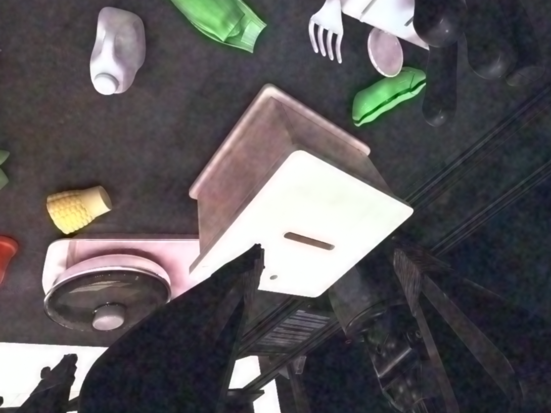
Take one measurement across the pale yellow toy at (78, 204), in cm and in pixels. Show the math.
Real size ~ 3.3 cm
Edge pixels: (71, 190), (88, 223)
Size in the image = sqrt((88 - 71)**2 + (223 - 190)**2) = 37 px
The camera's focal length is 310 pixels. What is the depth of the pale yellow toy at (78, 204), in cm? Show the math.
Depth = focal length * real size / size in the image = 310 * 3.3 / 37 = 27.6 cm
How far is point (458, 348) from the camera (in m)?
0.109
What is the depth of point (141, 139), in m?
0.283
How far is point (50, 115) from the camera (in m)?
0.247
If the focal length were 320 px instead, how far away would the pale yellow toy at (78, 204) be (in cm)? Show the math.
Depth = focal length * real size / size in the image = 320 * 3.3 / 37 = 28.5 cm
